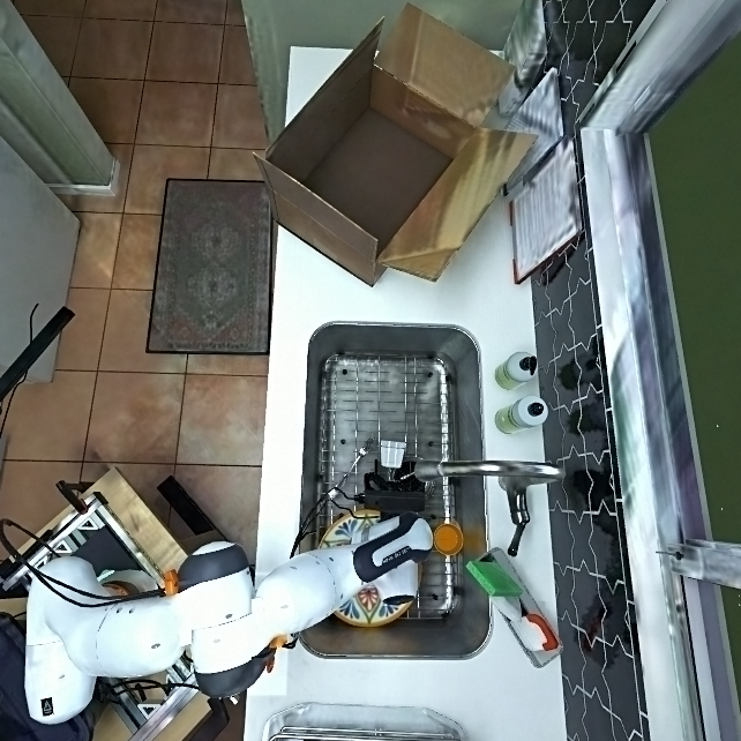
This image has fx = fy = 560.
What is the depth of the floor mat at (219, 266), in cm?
233.7
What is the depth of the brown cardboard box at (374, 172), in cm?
131.3
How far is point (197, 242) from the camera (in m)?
2.36
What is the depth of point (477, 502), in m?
1.31
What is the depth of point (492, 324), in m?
1.36
